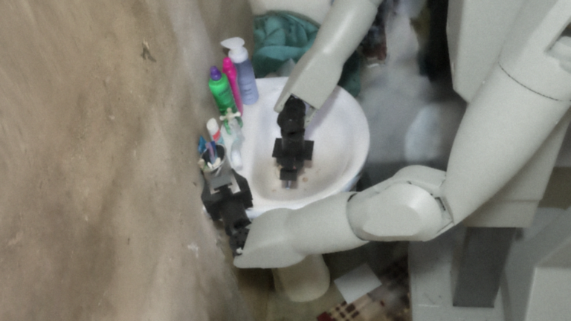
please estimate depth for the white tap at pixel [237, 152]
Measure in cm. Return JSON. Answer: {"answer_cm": 136.3}
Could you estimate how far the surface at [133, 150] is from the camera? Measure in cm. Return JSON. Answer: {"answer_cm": 100.9}
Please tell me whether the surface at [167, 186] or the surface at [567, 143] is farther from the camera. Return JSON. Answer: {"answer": "surface at [567, 143]"}
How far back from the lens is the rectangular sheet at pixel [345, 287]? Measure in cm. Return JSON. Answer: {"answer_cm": 208.5}
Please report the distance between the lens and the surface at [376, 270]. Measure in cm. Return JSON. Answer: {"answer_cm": 211.4}
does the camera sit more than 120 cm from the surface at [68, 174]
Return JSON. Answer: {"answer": false}
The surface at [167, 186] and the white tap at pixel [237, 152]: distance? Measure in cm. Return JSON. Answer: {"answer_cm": 25.0}
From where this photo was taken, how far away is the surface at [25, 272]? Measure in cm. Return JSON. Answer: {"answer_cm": 70.9}
